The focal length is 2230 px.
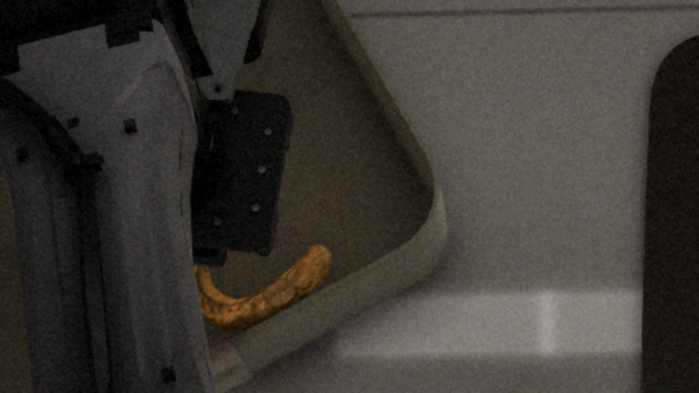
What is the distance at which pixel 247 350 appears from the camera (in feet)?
3.185

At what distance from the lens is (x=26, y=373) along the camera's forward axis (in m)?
1.028

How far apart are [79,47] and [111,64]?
1.4 centimetres

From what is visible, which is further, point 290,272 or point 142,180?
point 290,272

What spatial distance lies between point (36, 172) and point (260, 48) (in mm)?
266

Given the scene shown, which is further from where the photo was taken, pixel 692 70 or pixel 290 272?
pixel 692 70

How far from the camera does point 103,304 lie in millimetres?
624

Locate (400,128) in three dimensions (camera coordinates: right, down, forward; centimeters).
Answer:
(2.3, -3.0, 100.7)

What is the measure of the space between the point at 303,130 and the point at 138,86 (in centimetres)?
37.0

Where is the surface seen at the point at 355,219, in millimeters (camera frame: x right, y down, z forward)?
(3, 10, 1034)

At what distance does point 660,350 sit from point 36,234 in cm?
42.4

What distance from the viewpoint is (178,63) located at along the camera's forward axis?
27.99 inches

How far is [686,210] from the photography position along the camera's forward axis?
1.021 metres

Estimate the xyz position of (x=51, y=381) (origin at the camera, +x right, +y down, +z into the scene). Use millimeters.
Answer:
(-83, 51, 620)

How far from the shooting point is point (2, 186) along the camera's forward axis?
3.461 ft

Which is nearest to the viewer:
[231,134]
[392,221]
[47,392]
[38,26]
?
[47,392]

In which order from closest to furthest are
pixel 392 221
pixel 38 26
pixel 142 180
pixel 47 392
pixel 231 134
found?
pixel 47 392 < pixel 142 180 < pixel 38 26 < pixel 231 134 < pixel 392 221

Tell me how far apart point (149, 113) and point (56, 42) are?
43mm

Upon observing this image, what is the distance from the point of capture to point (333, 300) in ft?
3.180

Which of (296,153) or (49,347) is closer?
(49,347)

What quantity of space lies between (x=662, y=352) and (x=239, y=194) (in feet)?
0.759

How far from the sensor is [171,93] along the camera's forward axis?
0.695 metres

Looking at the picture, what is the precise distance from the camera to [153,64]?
0.687 m
